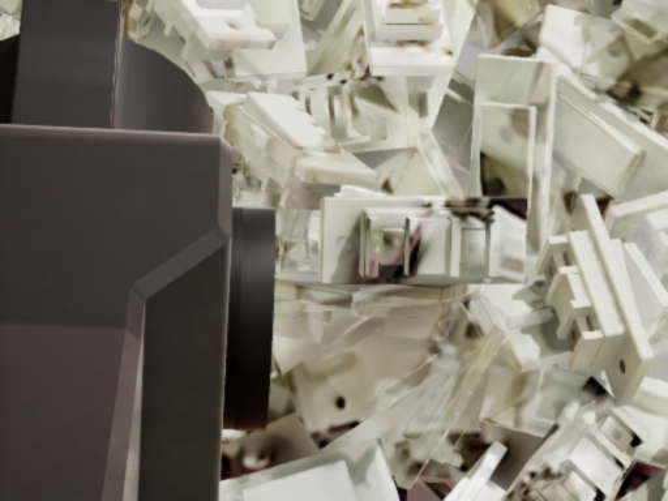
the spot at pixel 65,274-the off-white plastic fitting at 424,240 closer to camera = spot at pixel 65,274
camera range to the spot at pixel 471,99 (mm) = 690
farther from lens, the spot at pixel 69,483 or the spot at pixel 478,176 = spot at pixel 478,176
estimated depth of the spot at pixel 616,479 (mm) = 626
